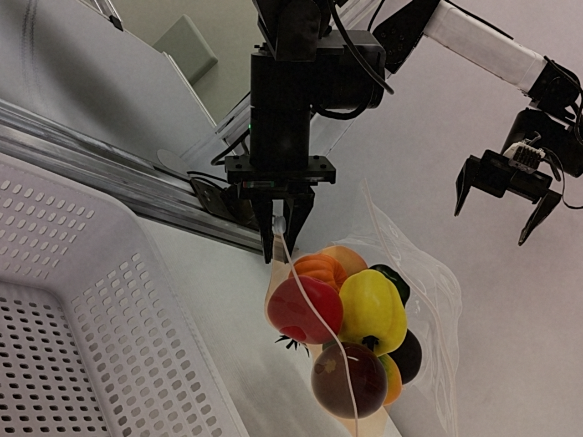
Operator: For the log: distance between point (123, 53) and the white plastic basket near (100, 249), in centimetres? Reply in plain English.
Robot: The distance of point (123, 53) from the white plastic basket near (100, 249) is about 78.0 centimetres.
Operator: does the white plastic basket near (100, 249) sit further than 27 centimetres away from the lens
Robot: yes
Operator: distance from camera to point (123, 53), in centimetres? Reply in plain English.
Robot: Relative to the camera, point (123, 53) sits at a depth of 133.1 centimetres.
